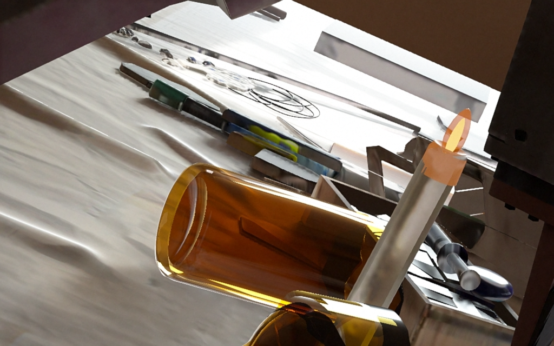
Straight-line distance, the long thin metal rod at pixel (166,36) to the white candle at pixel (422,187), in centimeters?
It comes to 74.9 cm.
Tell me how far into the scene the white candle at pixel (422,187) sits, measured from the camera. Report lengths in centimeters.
I'd estimate 81.3 cm.
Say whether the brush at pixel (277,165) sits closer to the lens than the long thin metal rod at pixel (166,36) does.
yes
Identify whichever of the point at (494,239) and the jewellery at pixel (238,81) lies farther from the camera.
It would be the jewellery at pixel (238,81).
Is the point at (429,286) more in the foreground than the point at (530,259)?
yes
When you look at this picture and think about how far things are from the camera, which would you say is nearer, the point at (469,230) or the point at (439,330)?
The point at (439,330) is closer.
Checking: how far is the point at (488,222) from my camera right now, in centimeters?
It's about 118.5 cm away.
